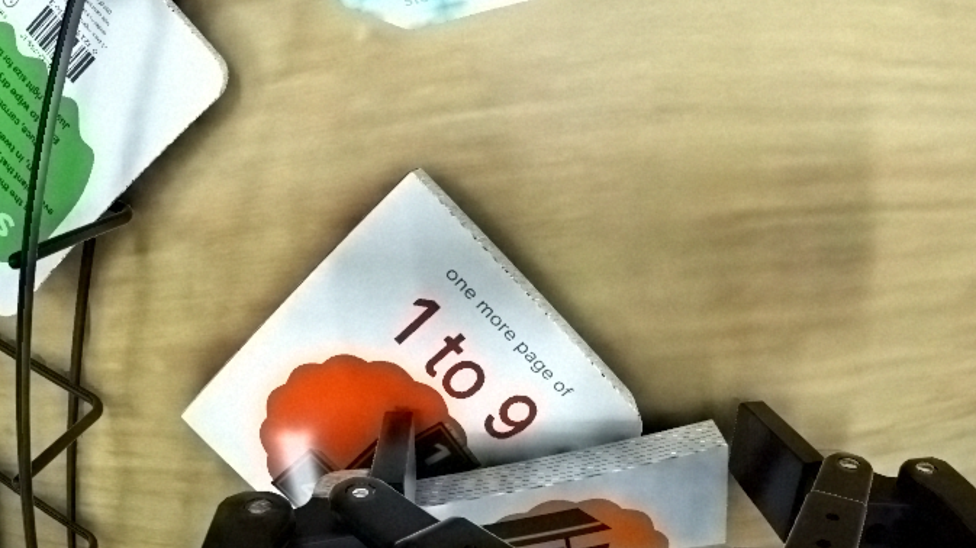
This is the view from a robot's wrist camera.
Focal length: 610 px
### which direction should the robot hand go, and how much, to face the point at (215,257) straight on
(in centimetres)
Left 10.1 centimeters / up 4.5 centimeters

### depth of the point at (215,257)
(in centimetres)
16.5 centimeters

